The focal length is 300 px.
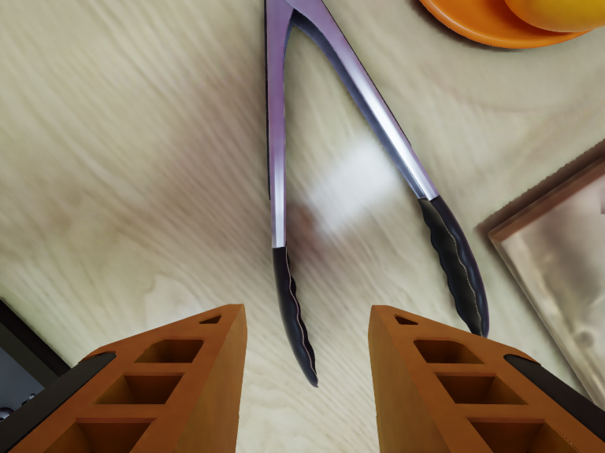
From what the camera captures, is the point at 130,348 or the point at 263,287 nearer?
the point at 130,348

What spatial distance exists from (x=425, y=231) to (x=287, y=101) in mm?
115

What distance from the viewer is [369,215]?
0.618ft

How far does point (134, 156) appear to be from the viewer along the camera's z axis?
179 millimetres

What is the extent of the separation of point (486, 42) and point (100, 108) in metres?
0.211

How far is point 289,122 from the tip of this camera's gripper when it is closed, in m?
0.122

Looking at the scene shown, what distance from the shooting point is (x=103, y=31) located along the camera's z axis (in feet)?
0.538

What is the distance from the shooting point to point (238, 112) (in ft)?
0.571

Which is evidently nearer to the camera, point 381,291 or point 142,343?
point 142,343

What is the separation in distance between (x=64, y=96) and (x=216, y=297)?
0.479ft

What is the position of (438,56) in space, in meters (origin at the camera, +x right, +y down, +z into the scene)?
(0.075, -0.094, 0.168)

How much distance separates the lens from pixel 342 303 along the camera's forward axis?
7.98 inches

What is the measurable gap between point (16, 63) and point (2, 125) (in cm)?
3.6

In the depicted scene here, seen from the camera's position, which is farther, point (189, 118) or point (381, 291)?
point (381, 291)

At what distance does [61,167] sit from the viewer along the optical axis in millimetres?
181

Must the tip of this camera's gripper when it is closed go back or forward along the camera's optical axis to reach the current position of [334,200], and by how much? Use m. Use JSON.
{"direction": "forward", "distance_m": 0.096}

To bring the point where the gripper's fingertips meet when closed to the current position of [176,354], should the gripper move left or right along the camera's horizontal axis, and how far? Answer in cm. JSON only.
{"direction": "left", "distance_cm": 3.0}

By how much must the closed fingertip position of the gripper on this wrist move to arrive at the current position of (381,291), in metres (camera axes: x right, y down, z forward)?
(0.051, 0.017, 0.111)

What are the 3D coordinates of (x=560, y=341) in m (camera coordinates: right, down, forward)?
(0.157, 0.070, 0.185)

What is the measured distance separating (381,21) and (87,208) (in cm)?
20.2

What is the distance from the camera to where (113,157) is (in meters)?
0.179

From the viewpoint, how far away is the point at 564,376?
0.217 meters

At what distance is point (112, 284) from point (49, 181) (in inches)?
2.85

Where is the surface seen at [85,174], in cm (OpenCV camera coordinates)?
(-12.9, -3.1, 18.2)

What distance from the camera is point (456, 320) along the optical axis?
20.6cm
